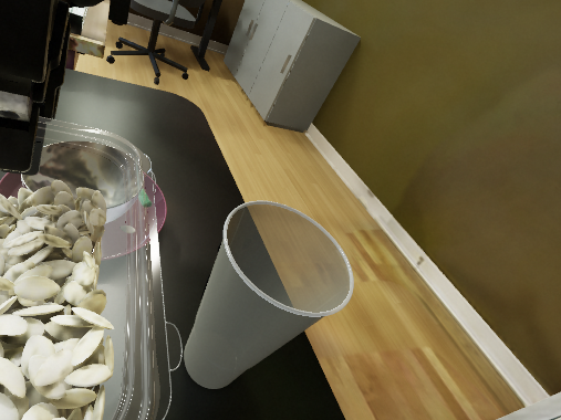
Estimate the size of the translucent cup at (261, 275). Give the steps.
Physical size: about 13.2 cm
Endpoints: (194, 321), (328, 232)
Size in the image = sqrt((328 - 194)^2 + (321 - 232)^2) = 161 px
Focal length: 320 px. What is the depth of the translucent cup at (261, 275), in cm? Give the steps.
Depth = focal length * physical size / size in the image = 320 * 13.2 / 161 = 26.2 cm
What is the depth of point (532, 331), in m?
1.419
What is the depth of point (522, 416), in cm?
78.3
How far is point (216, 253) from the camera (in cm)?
43.2
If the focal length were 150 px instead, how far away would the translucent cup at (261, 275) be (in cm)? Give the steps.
Depth = focal length * physical size / size in the image = 150 * 13.2 / 161 = 12.3 cm
